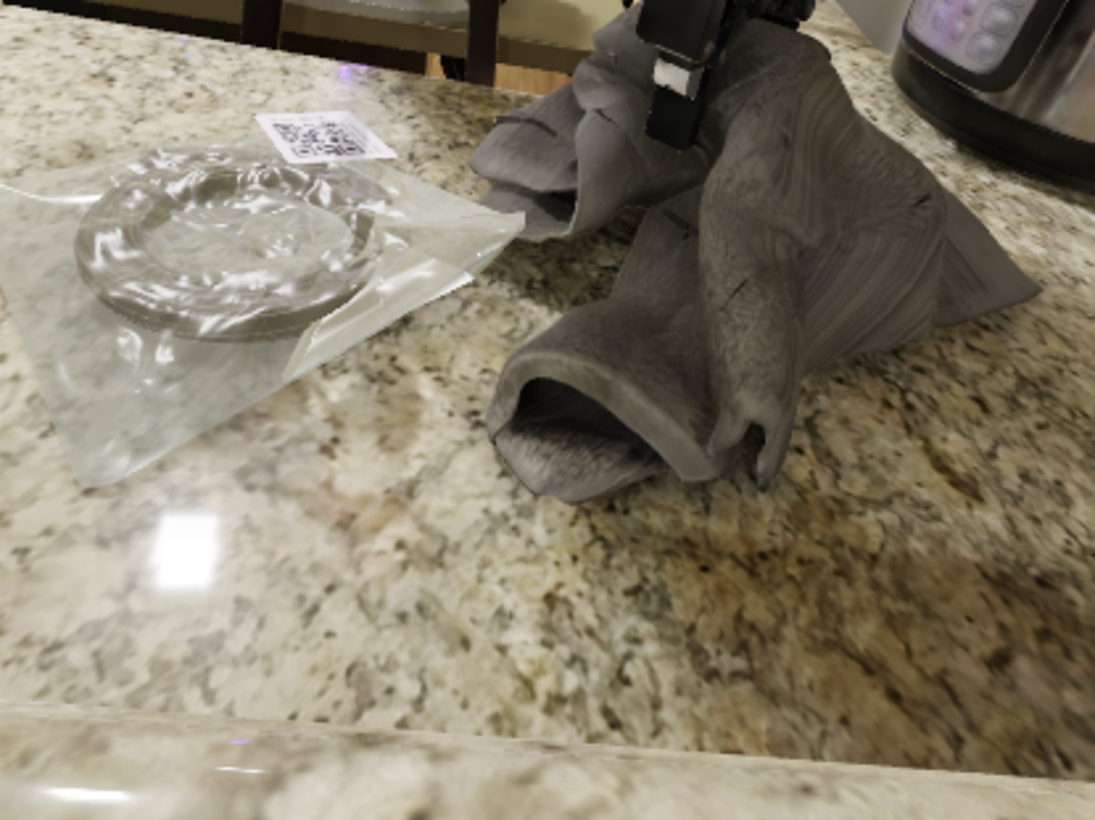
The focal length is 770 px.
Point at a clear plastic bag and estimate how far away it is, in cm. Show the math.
Location: (201, 291)
Edges: (23, 345), (437, 187)
Span in pixels = √((437 - 23)² + (345 - 187)²) = 443 px
Actual span ≈ 17.5 cm
Distance from the camera = focal length · actual span / span in pixels = 770 · 17.5 / 443 = 30.4 cm
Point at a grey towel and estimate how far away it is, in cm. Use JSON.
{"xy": [835, 212], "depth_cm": 30.6}
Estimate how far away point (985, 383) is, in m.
0.36
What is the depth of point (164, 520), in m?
0.23
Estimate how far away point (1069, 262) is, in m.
0.47
